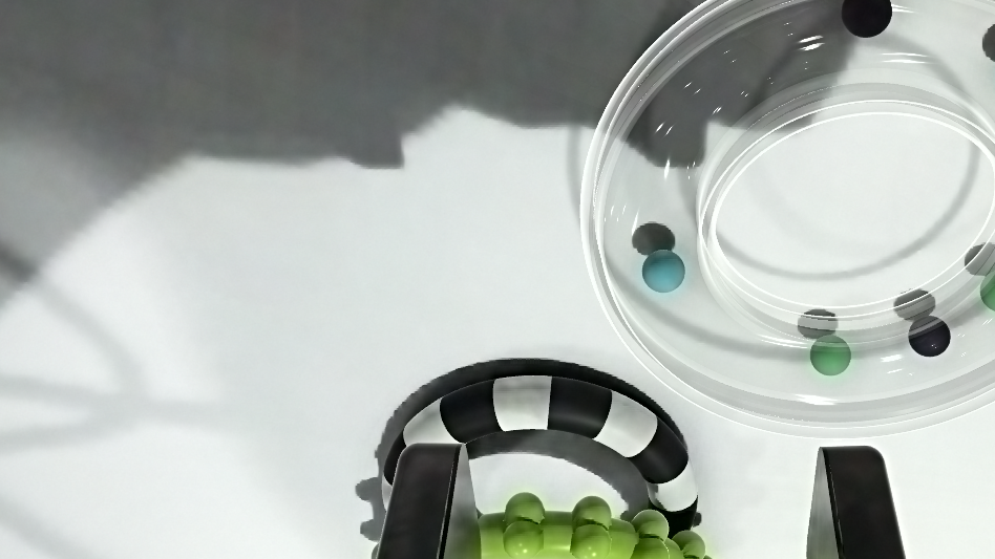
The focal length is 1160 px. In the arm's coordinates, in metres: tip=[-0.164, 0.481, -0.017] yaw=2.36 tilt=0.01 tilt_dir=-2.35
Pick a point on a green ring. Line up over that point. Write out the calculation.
Green ring: pixel (644, 556)
Going straight down, the gripper lands at: (641, 267)
Error right in the image ≈ 0.000 m
Error up in the image ≈ -0.063 m
Image right, in the arm's axes = (cos(yaw), sin(yaw)) = (cos(2.36), sin(2.36)) = (-0.710, 0.704)
Image up, in the arm's axes = (-sin(yaw), cos(yaw)) = (-0.704, -0.710)
Move = error right × image right + error up × image up = 0.000 × (-0.710, 0.704) + (-0.063) × (-0.704, -0.710) = (0.044, 0.045) m
Goal = tip + move = (-0.164, 0.481) + (0.044, 0.045) = (-0.120, 0.526) m
Distance to move = √(0.044² + 0.045²) = 0.063 m
Lined up already (within 0.02 m)? 0.063 ≥ 0.02, so no
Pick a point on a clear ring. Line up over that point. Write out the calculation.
Clear ring: pixel (780, 20)
Going straight down, the gripper lands at: (641, 267)
Error right in the image ≈ 0.018 m
Error up in the image ≈ 0.037 m
Image right, in the arm's axes = (cos(yaw), sin(yaw)) = (cos(2.36), sin(2.36)) = (-0.710, 0.704)
Image up, in the arm's axes = (-sin(yaw), cos(yaw)) = (-0.704, -0.710)
Move = error right × image right + error up × image up = 0.018 × (-0.710, 0.704) + 0.037 × (-0.704, -0.710) = (-0.039, -0.014) m
Goal = tip + move = (-0.164, 0.481) + (-0.039, -0.014) = (-0.203, 0.467) m
Distance to move = √((-0.039)² + (-0.014)²) = 0.041 m
Lined up already (within 0.02 m)? 0.041 ≥ 0.02, so no
